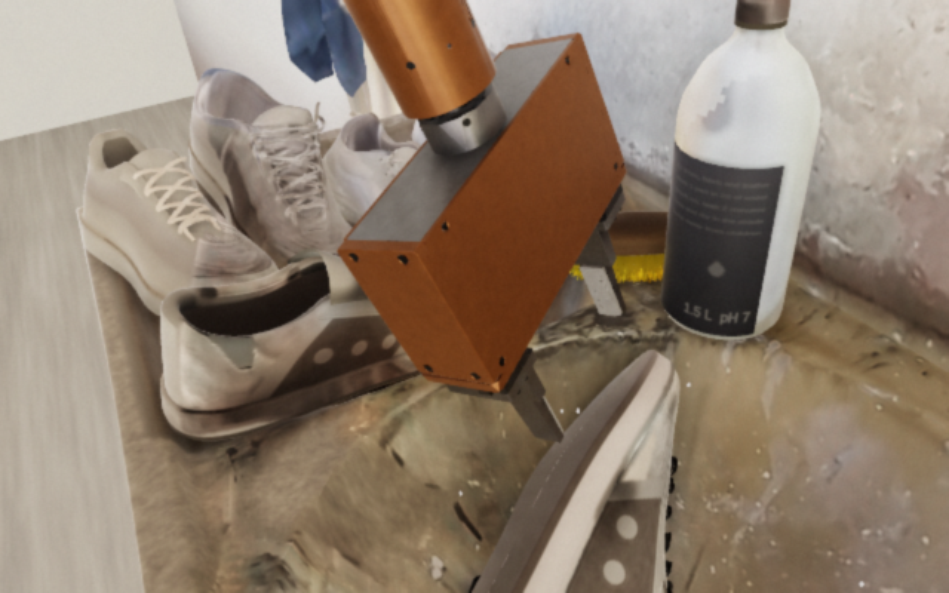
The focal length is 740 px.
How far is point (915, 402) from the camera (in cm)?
49.9
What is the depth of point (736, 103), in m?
0.467
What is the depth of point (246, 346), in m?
0.505
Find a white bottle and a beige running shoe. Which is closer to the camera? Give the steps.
White bottle: at (761, 138), depth ~ 46.8 cm
Beige running shoe: at (137, 229), depth ~ 64.8 cm
Compare the depths: 46.8 < 64.8
Answer: white bottle
